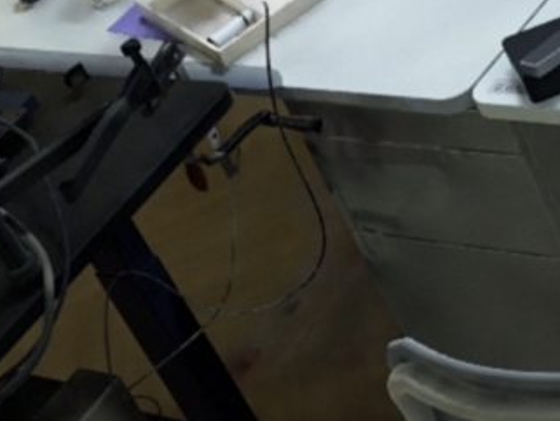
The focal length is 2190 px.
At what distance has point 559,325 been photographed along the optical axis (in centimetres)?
309.8

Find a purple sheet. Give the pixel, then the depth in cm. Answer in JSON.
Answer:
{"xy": [133, 21], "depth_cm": 328.3}

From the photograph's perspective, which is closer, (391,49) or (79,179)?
(79,179)

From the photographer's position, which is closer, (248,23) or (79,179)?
(79,179)

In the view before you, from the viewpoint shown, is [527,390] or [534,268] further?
[534,268]

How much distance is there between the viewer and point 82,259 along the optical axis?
9.001 ft

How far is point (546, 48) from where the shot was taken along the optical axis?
262.4 centimetres

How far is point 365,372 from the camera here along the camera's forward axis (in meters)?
3.599

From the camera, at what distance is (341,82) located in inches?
113.74

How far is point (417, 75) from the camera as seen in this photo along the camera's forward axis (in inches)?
111.04

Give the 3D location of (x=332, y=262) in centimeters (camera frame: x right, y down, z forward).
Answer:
(9.3, 9.3, 388.5)

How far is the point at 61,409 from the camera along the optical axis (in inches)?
118.31

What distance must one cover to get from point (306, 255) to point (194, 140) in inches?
43.24

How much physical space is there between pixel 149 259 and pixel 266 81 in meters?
0.403

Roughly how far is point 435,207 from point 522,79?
475mm

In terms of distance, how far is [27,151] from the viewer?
9.882ft

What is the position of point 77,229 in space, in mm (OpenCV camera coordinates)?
(-256, 24, 2781)

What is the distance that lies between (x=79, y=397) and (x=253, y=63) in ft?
1.696

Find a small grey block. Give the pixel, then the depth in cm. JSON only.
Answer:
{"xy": [546, 60], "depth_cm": 261.0}
